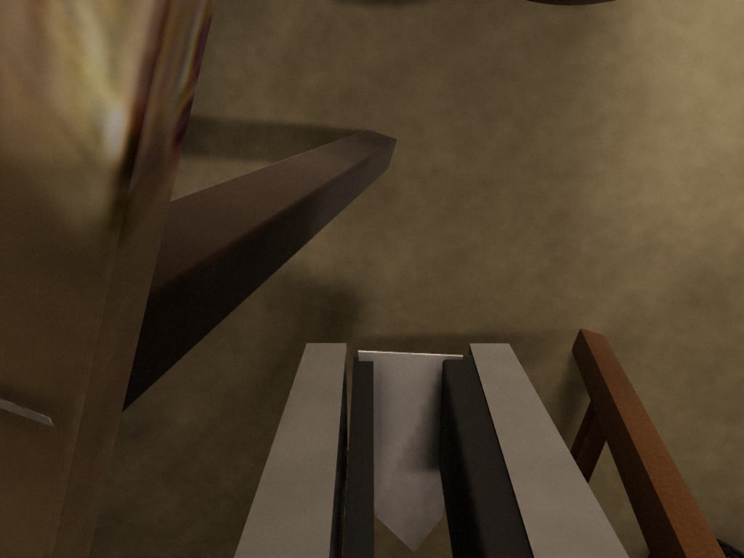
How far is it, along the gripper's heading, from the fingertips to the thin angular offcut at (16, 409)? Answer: approx. 0.022 metres
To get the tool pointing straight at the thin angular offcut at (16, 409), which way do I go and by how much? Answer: left 0.054 metres, down 0.013 metres
